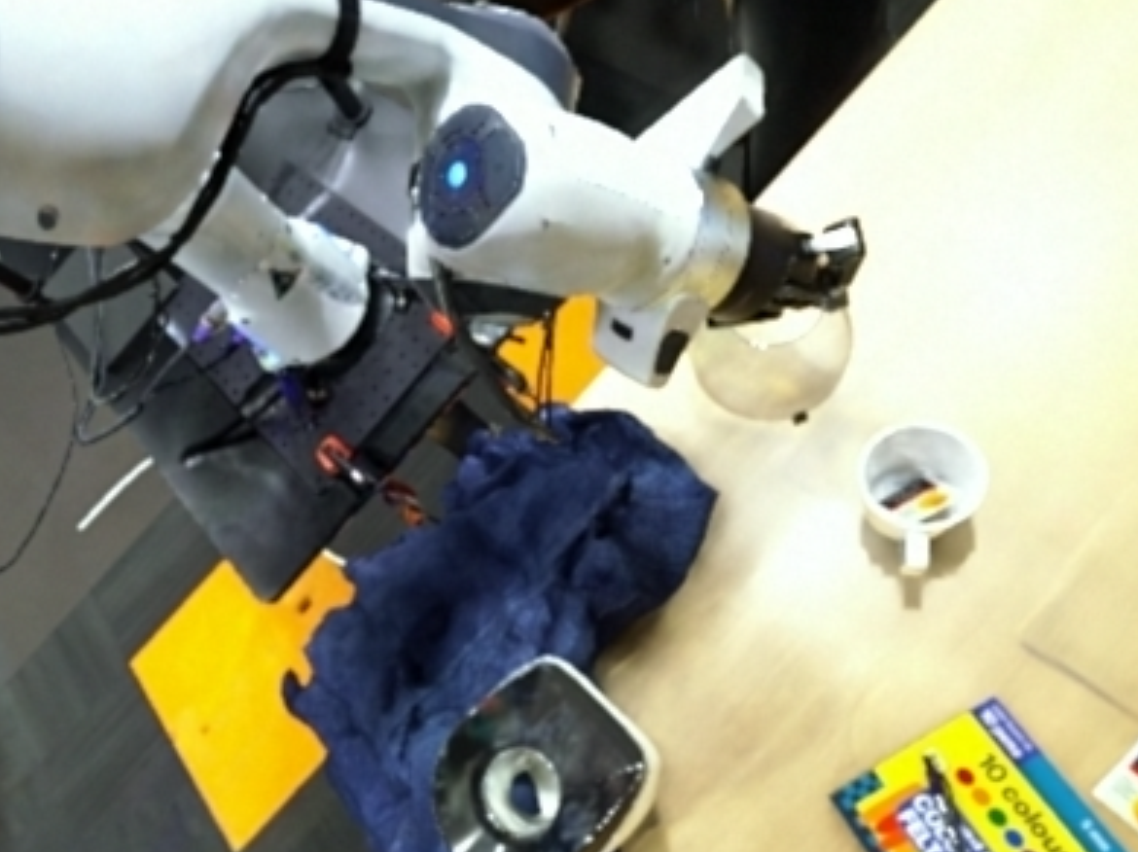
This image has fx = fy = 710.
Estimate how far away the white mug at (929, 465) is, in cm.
58.1
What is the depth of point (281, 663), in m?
1.757
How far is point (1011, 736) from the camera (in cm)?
59.5
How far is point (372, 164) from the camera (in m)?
0.994
